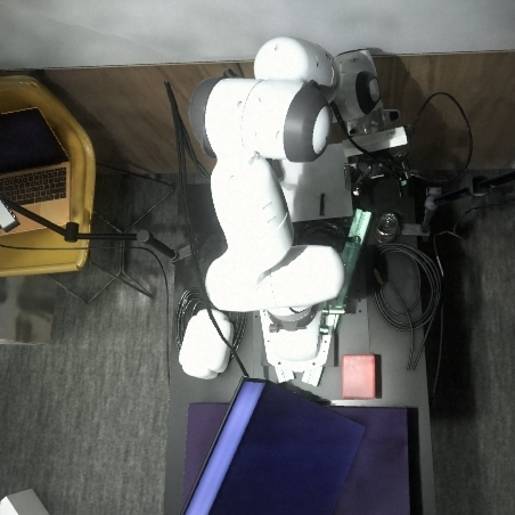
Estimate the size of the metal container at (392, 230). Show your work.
Physical span ≈ 7.7 cm
Edges: (387, 211), (387, 242)
Apparent span = 242 - 211 = 31 px
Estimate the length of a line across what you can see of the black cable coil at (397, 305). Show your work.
Physical span ≈ 14.6 cm
Edges: (375, 305), (438, 305)
Apparent span = 438 - 375 = 63 px
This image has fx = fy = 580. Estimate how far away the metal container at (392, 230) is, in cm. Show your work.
Distance from the camera = focal length × physical span / apparent span = 580 × 7.7 / 31 = 144.1 cm
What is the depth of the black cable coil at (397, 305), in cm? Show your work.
Distance from the camera = focal length × physical span / apparent span = 580 × 14.6 / 63 = 134.4 cm
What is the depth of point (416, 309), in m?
1.394
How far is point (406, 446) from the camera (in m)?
1.203
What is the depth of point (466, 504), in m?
2.063
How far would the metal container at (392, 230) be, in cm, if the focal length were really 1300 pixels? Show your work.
Distance from the camera = focal length × physical span / apparent span = 1300 × 7.7 / 31 = 322.9 cm
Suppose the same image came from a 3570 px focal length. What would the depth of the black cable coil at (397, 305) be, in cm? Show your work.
Distance from the camera = focal length × physical span / apparent span = 3570 × 14.6 / 63 = 827.3 cm
